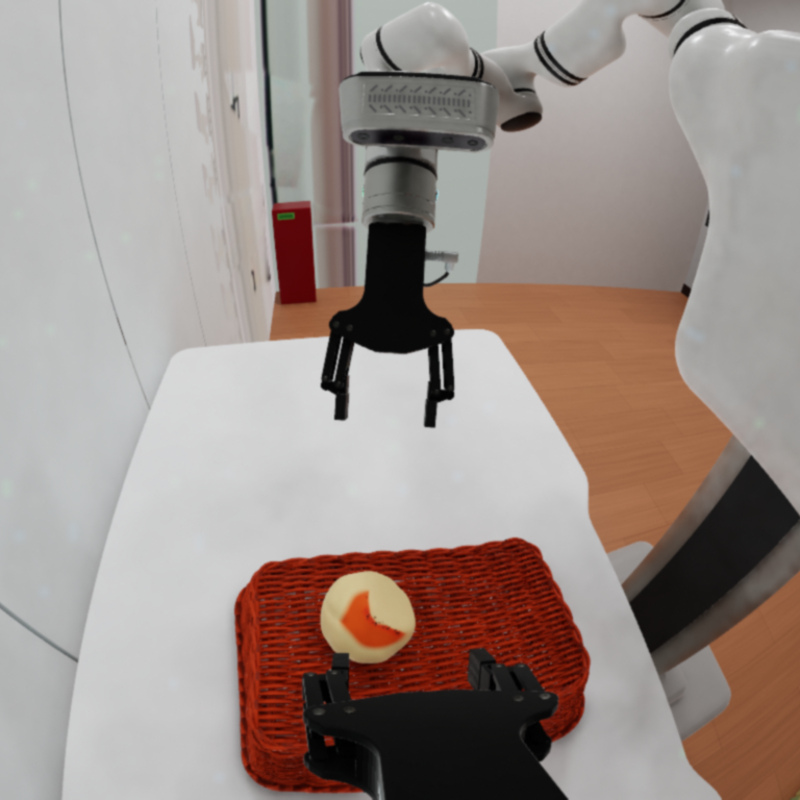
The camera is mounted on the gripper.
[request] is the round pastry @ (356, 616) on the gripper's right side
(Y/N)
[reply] N.
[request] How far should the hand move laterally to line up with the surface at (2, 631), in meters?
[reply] Roughly 0.297 m to the left.
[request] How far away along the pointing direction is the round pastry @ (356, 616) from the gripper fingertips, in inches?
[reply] Still 1.5 in.
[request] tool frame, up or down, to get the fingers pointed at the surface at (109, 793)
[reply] Move the gripper down.
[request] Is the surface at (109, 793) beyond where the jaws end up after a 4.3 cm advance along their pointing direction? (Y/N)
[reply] Y.
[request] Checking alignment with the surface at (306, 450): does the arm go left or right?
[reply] Left, no doubt.
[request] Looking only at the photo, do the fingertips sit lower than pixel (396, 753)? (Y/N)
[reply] N.
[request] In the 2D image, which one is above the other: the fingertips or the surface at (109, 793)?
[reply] The fingertips appear above the surface at (109, 793) in the 2D image.
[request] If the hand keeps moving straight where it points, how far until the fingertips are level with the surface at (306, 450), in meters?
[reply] The surface at (306, 450) is 0.317 m ahead.
